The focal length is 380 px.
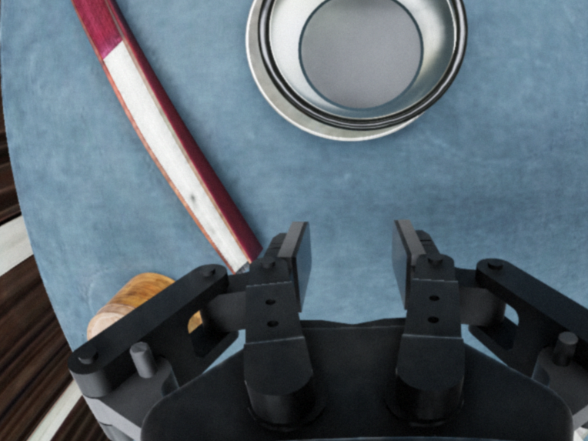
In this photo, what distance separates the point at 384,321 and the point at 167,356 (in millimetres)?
57

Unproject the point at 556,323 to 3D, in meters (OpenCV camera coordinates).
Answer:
(0.061, 0.027, 0.072)

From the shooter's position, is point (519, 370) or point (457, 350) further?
point (519, 370)

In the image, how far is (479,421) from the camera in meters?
0.054

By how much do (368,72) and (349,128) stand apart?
0.320ft

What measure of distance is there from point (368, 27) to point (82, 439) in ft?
3.264

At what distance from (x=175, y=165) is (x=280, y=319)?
20.1 cm

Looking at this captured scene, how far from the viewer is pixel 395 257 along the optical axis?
5.87 inches

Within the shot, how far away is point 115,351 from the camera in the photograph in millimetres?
80

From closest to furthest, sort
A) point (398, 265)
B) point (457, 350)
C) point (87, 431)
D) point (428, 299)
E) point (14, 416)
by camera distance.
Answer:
point (457, 350) → point (428, 299) → point (398, 265) → point (14, 416) → point (87, 431)

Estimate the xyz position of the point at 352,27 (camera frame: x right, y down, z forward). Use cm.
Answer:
(3.4, -12.7, 22.3)

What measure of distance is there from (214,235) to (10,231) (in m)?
0.397

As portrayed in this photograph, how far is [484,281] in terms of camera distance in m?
0.100

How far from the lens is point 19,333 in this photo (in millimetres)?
506

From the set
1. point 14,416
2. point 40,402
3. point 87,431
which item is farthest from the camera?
point 87,431

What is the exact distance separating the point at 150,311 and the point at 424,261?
0.268 ft

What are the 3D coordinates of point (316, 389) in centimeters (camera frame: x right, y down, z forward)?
(0.3, 3.2, 6.7)

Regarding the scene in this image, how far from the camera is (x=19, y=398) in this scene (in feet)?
1.774

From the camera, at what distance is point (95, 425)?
76.8cm

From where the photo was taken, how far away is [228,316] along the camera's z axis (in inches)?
4.56

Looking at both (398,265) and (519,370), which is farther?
(398,265)

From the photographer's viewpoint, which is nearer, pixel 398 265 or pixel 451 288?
pixel 451 288

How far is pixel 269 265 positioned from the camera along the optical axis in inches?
4.58
